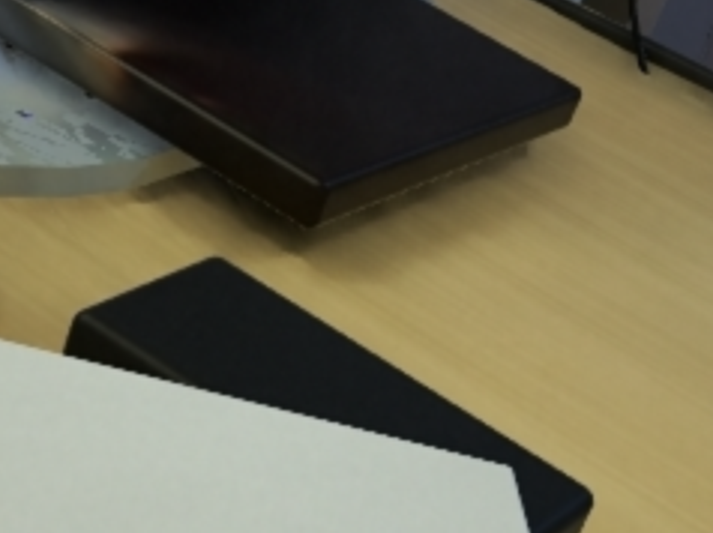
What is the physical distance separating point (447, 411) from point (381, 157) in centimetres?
18.7

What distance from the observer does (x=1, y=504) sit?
304 millimetres

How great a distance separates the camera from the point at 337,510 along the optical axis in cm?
33.3

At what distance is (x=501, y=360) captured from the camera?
766 millimetres

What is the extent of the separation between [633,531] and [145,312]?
182 mm

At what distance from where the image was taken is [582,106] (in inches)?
40.00

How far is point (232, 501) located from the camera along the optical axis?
1.067 feet

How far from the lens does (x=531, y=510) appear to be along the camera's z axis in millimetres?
600

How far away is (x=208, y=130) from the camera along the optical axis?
0.781 m

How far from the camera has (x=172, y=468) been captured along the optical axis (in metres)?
0.327

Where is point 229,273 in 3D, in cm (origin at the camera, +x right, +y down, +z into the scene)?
(-3.9, 0.2, 66.1)

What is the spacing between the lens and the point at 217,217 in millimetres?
788

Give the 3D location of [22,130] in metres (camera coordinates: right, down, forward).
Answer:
(-0.119, -0.048, 0.766)

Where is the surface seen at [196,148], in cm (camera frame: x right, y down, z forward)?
(-5.8, -4.3, 78.6)

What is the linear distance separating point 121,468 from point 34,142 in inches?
17.79
